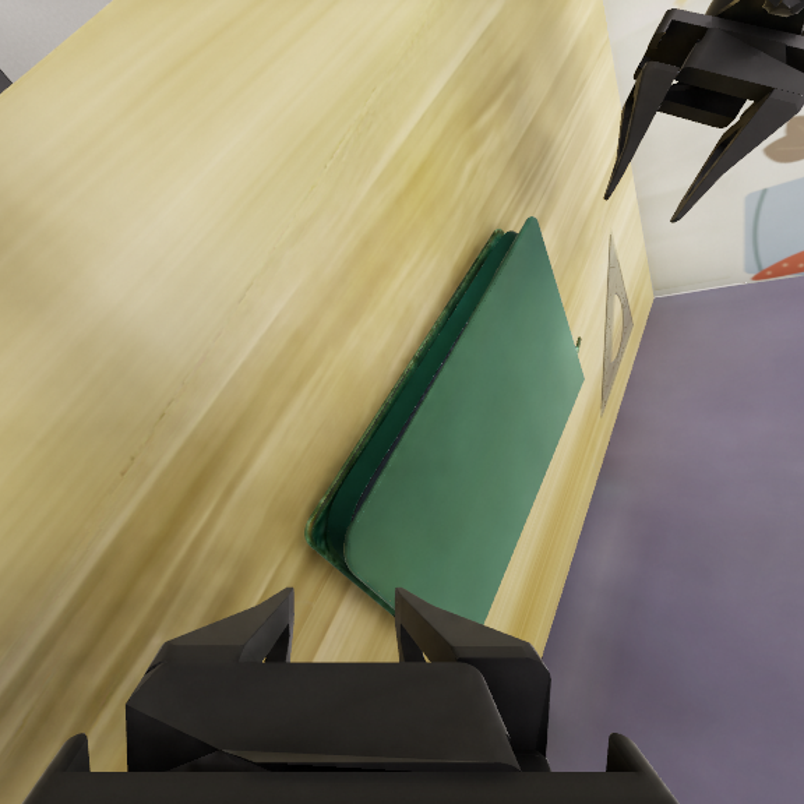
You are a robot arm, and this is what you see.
Tell me the horizontal and vertical moves to align the end effector with pixel <337, 131>. (in cm) Just the number. Use signs: + is left and down. 0.3, -21.1
Is the fingertip distance to pixel <243, 102> shorter than 50 cm? (yes/no) Yes
Along the approach vector, what's the offset from the TCP to pixel <337, 131>, in cm? Just the number. 8.5
